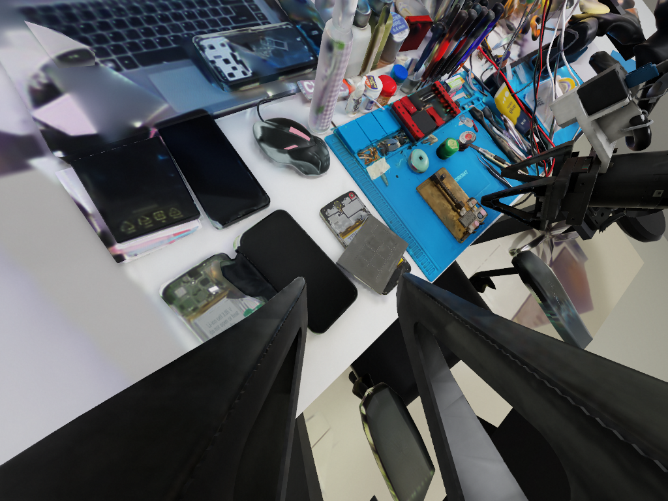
Give me the direct distance from the gray metal stencil at x=365, y=250 to the black box at x=122, y=183. A rough figure will do. Answer: 30 centimeters
How far from the camera would you say pixel x=318, y=328 is? A rough figure will do. Answer: 25 centimeters
Checking: how far is pixel x=260, y=73 from my camera right now? A rough figure will do. Answer: 30 centimeters
What is the distance between the camera and the black box at x=122, y=183? A rough figure will do. Answer: 23 centimeters
What is the depth value of the pink plaid spray bottle at x=338, y=58? A rough figure will do. Answer: 23 centimeters
If you stretched a string from the opened phone at x=280, y=45 straight to the pink plaid spray bottle at x=338, y=58, how long would it be? A rough figure will do. Answer: 17 centimeters
